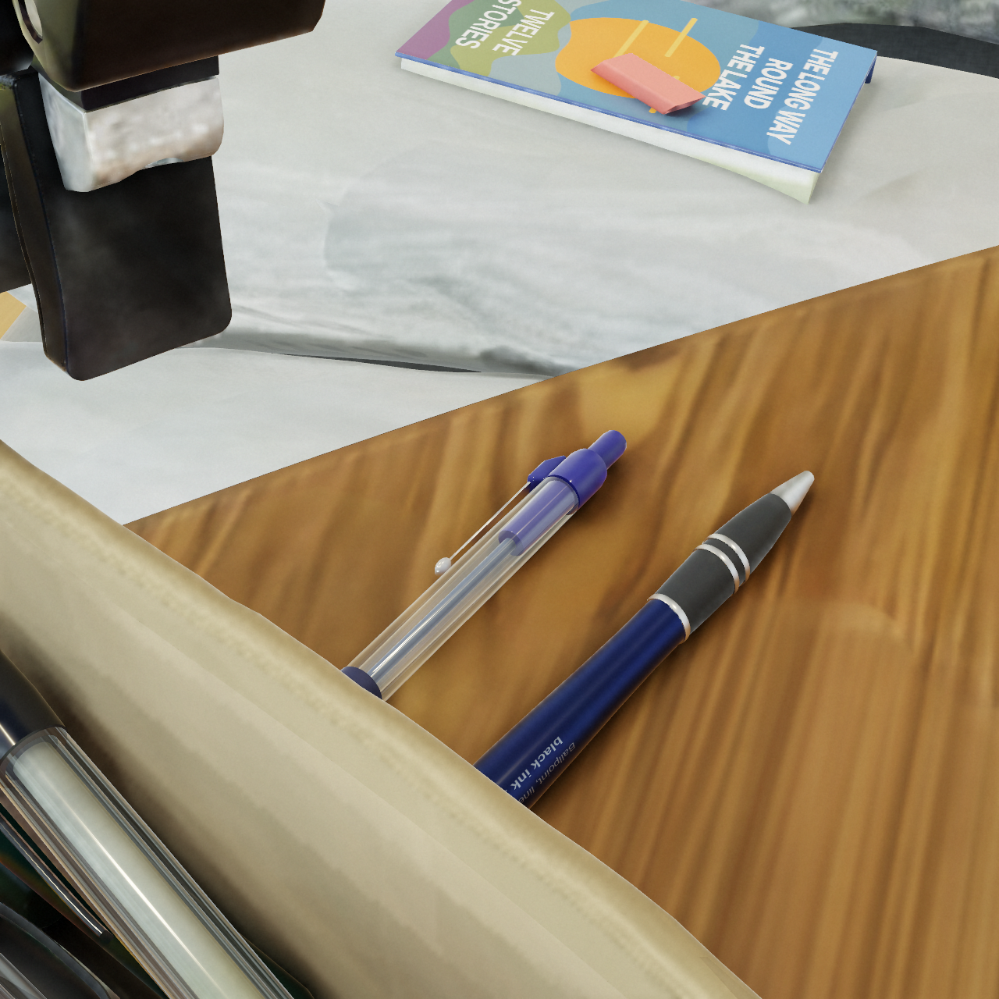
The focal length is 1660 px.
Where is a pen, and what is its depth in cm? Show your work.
Position in the image: (135, 898)
Edge pixels: (75, 883), (146, 824)
Size in the image = √((146 − 75)² + (883 − 824)²) = 92 px
Real size ≈ 1.0 cm
Depth = focal length × real size ÷ size in the image = 1660 × 1.0 ÷ 92 = 18.0 cm
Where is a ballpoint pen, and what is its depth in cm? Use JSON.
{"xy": [615, 663], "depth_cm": 29.8}
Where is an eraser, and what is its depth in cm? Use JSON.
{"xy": [664, 88], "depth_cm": 87.6}
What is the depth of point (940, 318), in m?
0.39
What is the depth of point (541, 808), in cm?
28.6
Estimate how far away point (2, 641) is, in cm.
21.8
